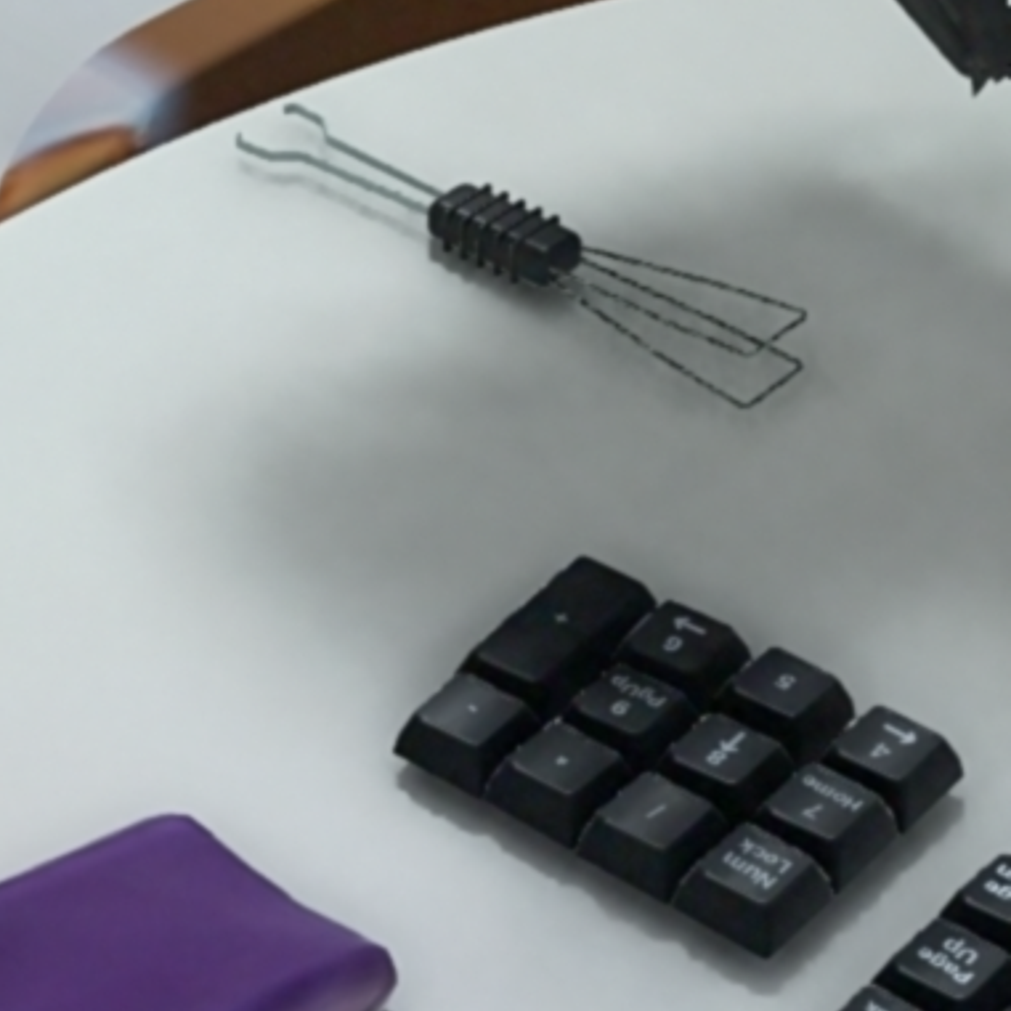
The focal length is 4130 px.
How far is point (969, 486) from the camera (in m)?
0.712
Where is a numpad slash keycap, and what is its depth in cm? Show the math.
Pixel: (638, 850)
Edges: (628, 883), (681, 788)
Size in pixels = sqrt((681 - 628)^2 + (883 - 788)^2) = 109 px
True size ≈ 1.7 cm
Depth = focal length * true size / size in pixels = 4130 * 1.7 / 109 = 64.4 cm
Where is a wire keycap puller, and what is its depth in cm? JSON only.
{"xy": [542, 240], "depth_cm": 75.4}
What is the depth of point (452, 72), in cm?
81.5
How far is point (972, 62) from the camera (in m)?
0.720
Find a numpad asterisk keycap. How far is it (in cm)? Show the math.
Pixel: (545, 800)
Edges: (532, 827), (586, 738)
Size in pixels = sqrt((586 - 532)^2 + (827 - 738)^2) = 104 px
True size ≈ 1.7 cm
Depth = focal length * true size / size in pixels = 4130 * 1.7 / 104 = 67.5 cm
